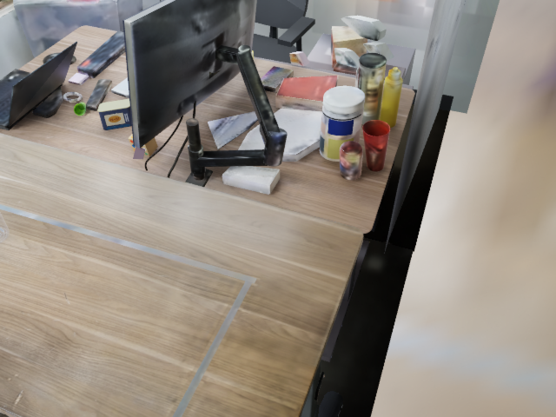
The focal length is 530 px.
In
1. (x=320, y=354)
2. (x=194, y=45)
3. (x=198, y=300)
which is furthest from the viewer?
(x=194, y=45)

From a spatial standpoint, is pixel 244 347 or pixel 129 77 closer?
pixel 244 347

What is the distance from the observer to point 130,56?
131.4 cm

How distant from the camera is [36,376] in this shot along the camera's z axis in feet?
3.647

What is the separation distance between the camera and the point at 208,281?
50.35 inches

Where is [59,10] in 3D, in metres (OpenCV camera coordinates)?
(-1.078, -0.975, 2.627)

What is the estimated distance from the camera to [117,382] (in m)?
1.100

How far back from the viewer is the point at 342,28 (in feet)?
7.347

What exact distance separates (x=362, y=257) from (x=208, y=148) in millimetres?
1018

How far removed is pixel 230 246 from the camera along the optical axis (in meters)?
1.357

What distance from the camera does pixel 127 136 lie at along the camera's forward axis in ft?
5.726

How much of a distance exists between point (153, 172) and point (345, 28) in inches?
43.90

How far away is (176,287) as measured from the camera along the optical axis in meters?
1.269

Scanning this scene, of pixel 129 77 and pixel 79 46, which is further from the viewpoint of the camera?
pixel 79 46

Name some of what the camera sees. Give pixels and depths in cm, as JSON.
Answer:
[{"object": "white tub", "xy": [347, 116], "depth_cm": 153.3}, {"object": "red cup", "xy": [372, 134], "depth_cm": 158.7}, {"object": "long flat dark box", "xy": [89, 68], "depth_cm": 200.5}, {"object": "black laptop", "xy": [22, 98], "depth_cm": 172.4}, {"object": "white flat box", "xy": [251, 177], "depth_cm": 154.6}, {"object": "multicoloured jar", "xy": [347, 160], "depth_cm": 152.4}]

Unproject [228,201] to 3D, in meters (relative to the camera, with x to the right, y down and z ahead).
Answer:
(-0.138, -0.020, 1.473)

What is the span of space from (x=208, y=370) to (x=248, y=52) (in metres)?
0.879

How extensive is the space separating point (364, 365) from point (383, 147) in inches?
37.24
